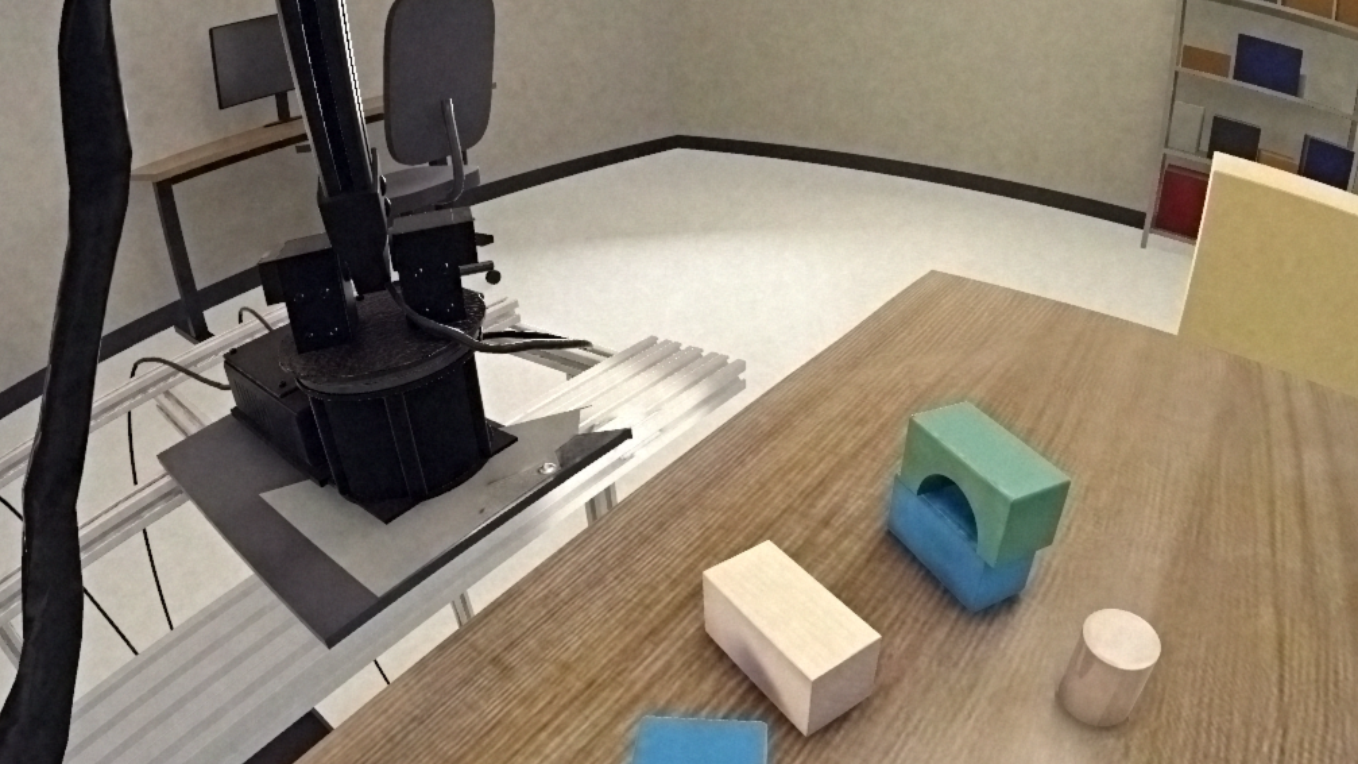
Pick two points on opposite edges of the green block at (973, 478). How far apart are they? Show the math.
Actual size ≈ 6.9 cm
Opposite edges: (907, 428), (1053, 539)
Size in pixels = √((1053 − 907)² + (539 − 428)²) = 183 px
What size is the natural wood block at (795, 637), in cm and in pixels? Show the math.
Actual size ≈ 6.6 cm
Opposite edges: (723, 561), (858, 702)
Size in pixels = √((858 − 723)² + (702 − 561)²) = 195 px
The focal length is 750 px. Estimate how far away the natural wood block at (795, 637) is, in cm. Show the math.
Distance from the camera = focal length × actual size / size in pixels = 750 × 6.6 / 195 = 25.4 cm
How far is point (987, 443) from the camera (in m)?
0.267
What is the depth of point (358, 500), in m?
0.327
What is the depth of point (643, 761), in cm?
15.5
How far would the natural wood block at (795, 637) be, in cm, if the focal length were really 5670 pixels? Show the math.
Distance from the camera = focal length × actual size / size in pixels = 5670 × 6.6 / 195 = 191.9 cm
